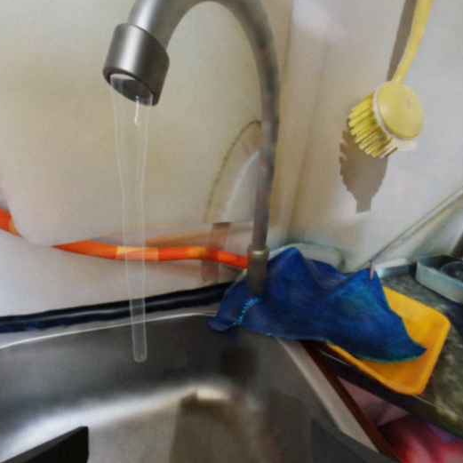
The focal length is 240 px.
Need to align with the yellow scrub brush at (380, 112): what's my horizontal and vertical correction in cm?
right: 16.8 centimeters; up: 21.4 centimeters
Need to align with point (394, 225): what's my horizontal and vertical correction in cm?
right: 29.5 centimeters; up: 11.4 centimeters
The blue cloth at (338, 306) on the left side of the tool? (yes/no)
no
lateral delta fingertips to point (340, 408)
(Unit: cm)
right: 11.3 centimeters
Would moving the gripper 10 centimeters in its pointing direction leave it still before the blue cloth at (338, 306)? (yes/no)
yes
Fingertips to point (212, 334): how far in cm?
23.6 centimeters
From the tips of the fingers, how far forward along the approach axis is the yellow scrub brush in cm?
15.2 centimeters
